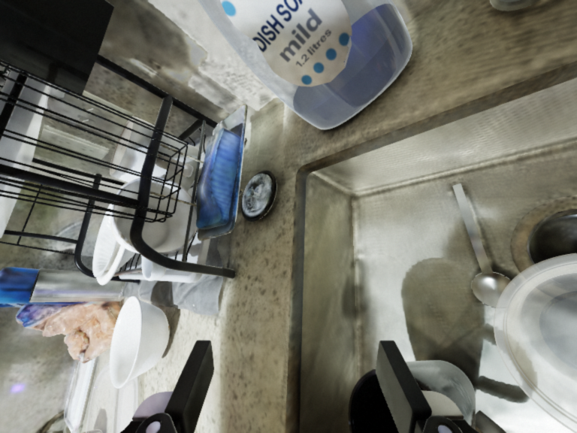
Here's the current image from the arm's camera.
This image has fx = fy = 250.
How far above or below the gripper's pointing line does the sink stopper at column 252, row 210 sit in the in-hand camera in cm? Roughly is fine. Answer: up: 1 centimetre
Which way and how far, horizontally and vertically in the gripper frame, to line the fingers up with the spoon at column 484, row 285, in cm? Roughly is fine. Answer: right: 23 centimetres, down: 5 centimetres
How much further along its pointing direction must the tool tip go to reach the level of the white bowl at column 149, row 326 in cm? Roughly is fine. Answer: 24 centimetres
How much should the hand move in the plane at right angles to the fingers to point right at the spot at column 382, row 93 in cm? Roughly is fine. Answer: right: 10 centimetres, up: 16 centimetres
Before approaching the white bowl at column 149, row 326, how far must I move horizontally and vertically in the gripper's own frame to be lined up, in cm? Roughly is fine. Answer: left: 24 centimetres, down: 19 centimetres
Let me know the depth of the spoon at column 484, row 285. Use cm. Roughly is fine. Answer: 30 centimetres
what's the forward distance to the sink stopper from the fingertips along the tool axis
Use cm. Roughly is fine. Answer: 25 centimetres
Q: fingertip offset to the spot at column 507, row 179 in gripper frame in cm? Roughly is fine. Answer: right: 27 centimetres, up: 6 centimetres, forward: 19 centimetres
